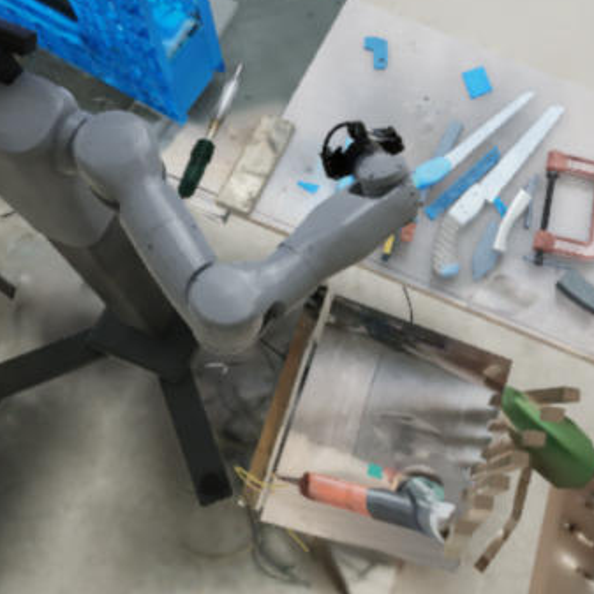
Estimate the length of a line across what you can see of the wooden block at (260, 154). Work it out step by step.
Physical size ~ 22.6 cm
Edges: (230, 211), (280, 118)
Size in the image = sqrt((280 - 230)**2 + (211 - 118)**2) = 106 px
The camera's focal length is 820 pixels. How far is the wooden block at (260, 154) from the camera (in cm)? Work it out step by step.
Distance from the camera = focal length * physical size / size in the image = 820 * 22.6 / 106 = 174.8 cm
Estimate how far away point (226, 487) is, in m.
2.125
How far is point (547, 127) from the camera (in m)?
1.758
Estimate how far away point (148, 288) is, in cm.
194.6
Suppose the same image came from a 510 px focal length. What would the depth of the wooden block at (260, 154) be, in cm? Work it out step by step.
Distance from the camera = focal length * physical size / size in the image = 510 * 22.6 / 106 = 108.7 cm
